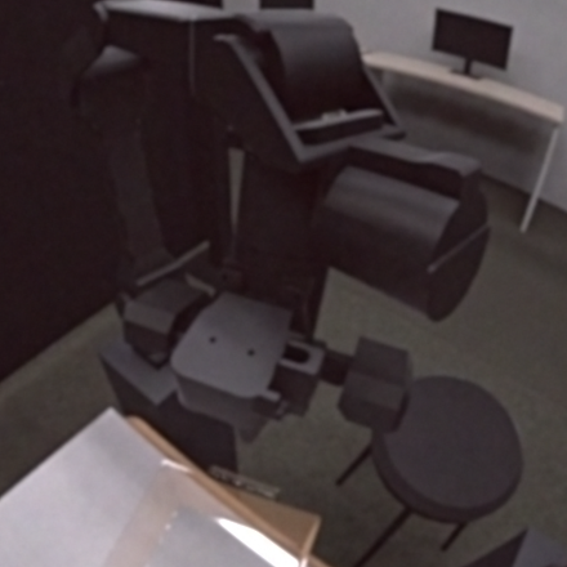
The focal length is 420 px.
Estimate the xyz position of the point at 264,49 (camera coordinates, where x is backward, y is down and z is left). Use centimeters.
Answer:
(-15.4, -9.8, 0.6)

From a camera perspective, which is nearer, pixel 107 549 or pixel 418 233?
pixel 418 233

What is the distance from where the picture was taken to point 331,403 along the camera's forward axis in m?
1.318

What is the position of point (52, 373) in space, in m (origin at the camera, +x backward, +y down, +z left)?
(-1.338, 0.321, 0.851)

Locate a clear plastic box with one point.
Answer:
(196, 541)

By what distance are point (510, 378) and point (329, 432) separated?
77.7cm

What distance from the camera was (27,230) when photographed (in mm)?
1125

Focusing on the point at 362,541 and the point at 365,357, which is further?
the point at 362,541

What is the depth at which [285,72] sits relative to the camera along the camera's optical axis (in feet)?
0.502

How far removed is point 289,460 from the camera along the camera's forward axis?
115.1 centimetres

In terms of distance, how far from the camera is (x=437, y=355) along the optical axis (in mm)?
1504

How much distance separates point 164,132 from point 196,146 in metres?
0.189

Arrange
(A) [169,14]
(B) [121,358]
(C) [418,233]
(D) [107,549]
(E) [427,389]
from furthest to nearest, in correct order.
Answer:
(E) [427,389] > (B) [121,358] > (D) [107,549] > (A) [169,14] > (C) [418,233]

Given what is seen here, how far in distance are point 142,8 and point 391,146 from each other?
7.54 inches

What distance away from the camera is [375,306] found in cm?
170.0

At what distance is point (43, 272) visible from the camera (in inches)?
48.58

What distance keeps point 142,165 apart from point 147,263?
0.111 m

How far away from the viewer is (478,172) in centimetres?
14.4
